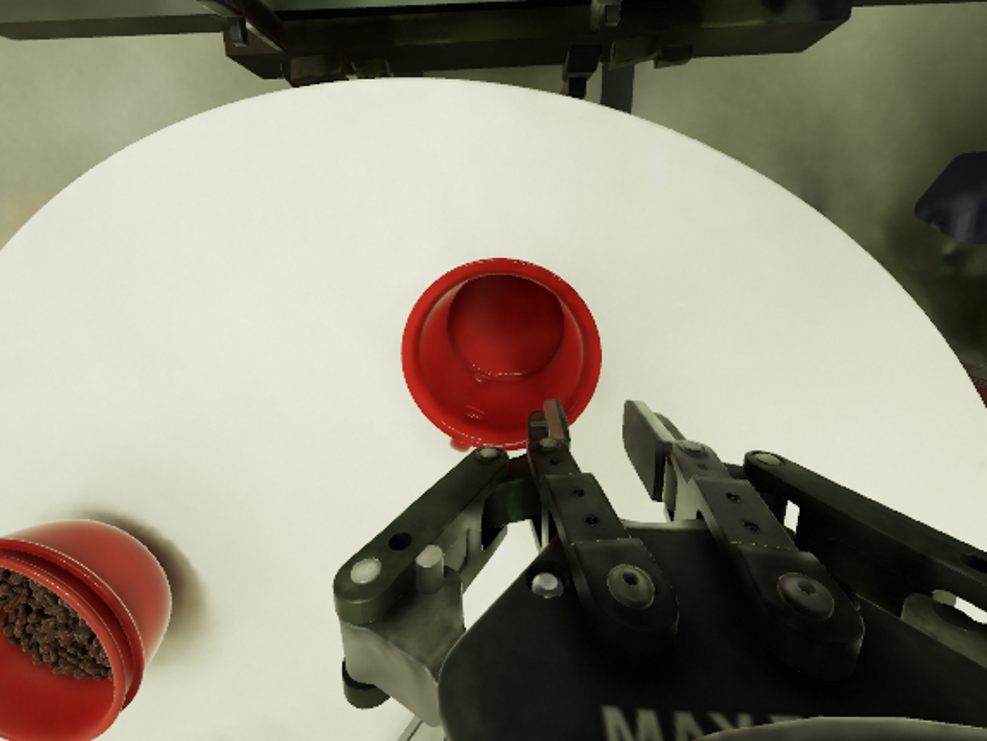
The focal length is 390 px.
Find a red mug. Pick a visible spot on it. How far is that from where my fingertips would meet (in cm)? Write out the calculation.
Where the fingertips would meet: pixel (593, 423), depth ~ 16.3 cm
Red mug: pixel (511, 313), depth ~ 25.3 cm
Forward = object depth - fingertip depth = 25.3 - 16.3 = 9.0 cm
Right of the fingertips ~ -2.8 cm
Down from the fingertips ~ -4.9 cm
Total distance = sqrt(forward**2 + right**2 + down**2) = sqrt(9.0**2 + (-2.8)**2 + (-4.9)**2) = 10.6 cm
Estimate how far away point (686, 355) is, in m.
0.253
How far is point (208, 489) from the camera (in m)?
0.305
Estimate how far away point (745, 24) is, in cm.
23.6
